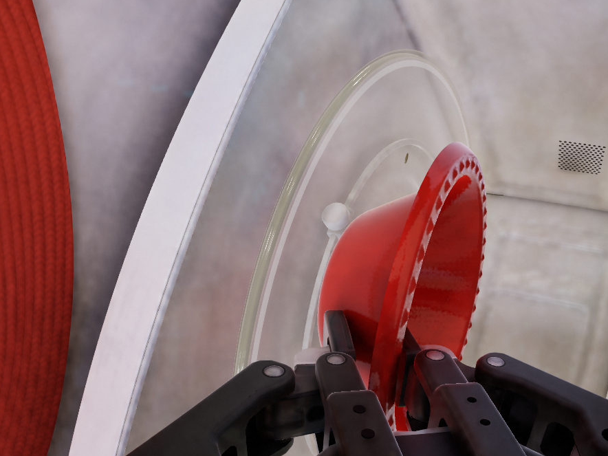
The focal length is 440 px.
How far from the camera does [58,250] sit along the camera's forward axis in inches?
6.49

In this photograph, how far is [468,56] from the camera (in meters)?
0.315

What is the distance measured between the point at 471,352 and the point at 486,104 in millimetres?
280

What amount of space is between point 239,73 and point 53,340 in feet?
0.458

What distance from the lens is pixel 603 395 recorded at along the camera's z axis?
1.228 ft

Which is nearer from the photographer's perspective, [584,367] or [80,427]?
[80,427]

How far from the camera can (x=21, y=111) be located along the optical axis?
0.141 m

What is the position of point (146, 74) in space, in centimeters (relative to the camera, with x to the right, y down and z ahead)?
(-7.5, -7.3, 19.1)

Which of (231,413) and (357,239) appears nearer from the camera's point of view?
(231,413)

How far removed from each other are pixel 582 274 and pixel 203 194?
46.2 cm

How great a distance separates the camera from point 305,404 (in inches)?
4.51

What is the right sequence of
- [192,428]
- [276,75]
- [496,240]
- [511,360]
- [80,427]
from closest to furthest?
[192,428]
[511,360]
[80,427]
[276,75]
[496,240]

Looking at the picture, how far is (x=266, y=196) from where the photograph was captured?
0.630 ft

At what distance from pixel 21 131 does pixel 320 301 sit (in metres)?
0.140

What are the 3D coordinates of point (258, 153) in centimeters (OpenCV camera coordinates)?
(-2.0, -3.2, 18.5)

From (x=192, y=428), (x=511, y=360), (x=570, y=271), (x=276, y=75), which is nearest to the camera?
(x=192, y=428)

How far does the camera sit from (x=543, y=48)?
0.271m

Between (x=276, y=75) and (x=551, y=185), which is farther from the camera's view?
(x=551, y=185)

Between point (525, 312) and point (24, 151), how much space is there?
0.498 m

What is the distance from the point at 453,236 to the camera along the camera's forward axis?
23.1 centimetres

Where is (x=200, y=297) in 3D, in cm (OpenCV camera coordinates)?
(-4.1, 2.7, 16.9)

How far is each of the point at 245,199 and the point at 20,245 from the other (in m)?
0.096

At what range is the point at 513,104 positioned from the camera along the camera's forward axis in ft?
1.149
